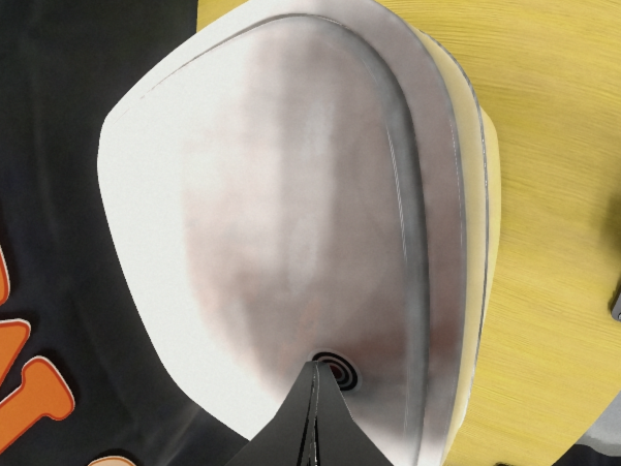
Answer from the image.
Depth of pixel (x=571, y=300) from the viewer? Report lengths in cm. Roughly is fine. Approximately 26 cm.
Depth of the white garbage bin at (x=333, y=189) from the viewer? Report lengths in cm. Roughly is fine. Approximately 7 cm.
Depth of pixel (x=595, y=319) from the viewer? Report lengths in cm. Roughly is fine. Approximately 24 cm.
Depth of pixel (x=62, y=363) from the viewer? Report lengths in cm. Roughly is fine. Approximately 33 cm.
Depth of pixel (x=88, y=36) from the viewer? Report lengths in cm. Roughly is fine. Approximately 29 cm.
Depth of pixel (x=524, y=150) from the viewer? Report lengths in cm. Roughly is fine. Approximately 26 cm.
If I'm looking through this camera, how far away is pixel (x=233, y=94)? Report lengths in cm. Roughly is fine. Approximately 8 cm.
